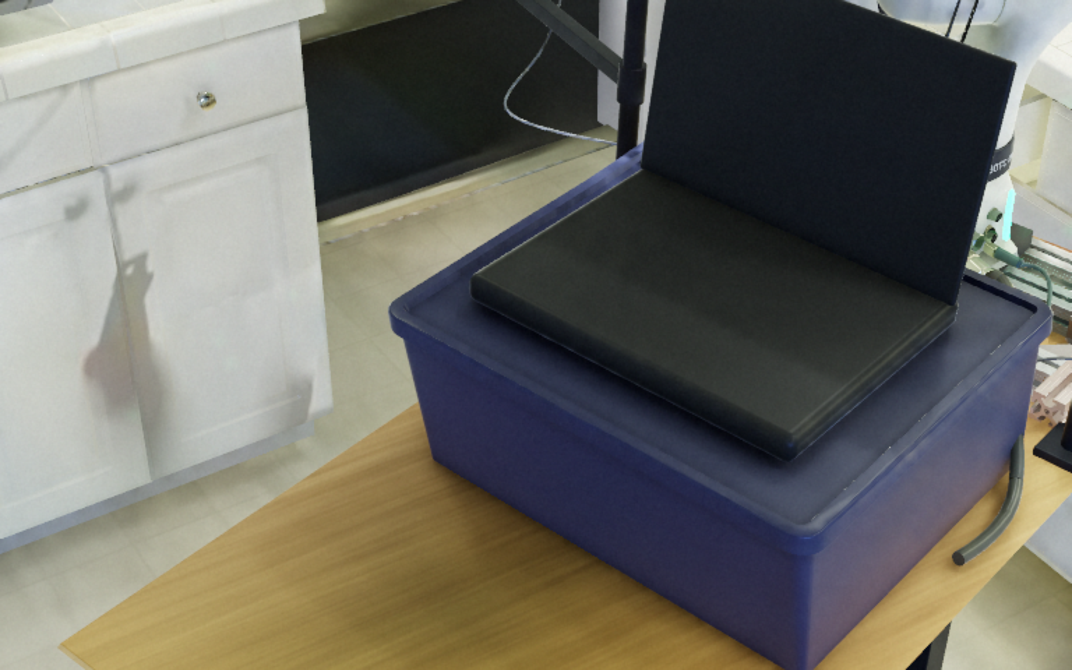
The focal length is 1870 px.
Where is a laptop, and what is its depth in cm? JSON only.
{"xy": [754, 293], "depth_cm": 179.2}
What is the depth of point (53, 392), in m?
2.909
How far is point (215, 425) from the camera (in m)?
3.126
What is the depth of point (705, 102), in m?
1.892
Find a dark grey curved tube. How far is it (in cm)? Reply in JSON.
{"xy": [987, 542], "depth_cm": 182.8}
